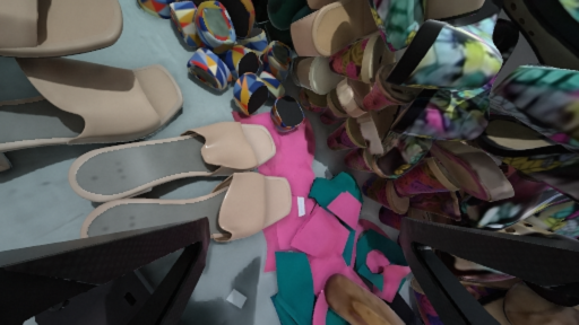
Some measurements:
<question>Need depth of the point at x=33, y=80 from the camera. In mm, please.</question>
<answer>Roughly 142 millimeters.</answer>
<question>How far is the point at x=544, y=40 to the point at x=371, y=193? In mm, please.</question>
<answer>Roughly 296 millimeters.</answer>
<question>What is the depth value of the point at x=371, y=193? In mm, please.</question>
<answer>Roughly 356 millimeters.</answer>
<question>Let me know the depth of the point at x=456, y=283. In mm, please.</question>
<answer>Roughly 62 millimeters.</answer>
